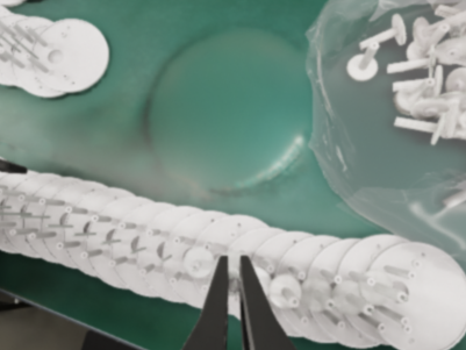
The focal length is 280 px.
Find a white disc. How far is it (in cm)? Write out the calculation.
Pixel: (222, 238)
Opposite edges: (220, 218), (233, 241)
Apparent span = √((233 − 220)² + (241 − 218)²) = 26 px
True span ≈ 1.8 cm
Depth = focal length × true span ÷ apparent span = 280 × 1.8 ÷ 26 = 19.4 cm
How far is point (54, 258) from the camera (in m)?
0.209
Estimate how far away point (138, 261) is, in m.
0.196
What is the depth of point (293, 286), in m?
0.173
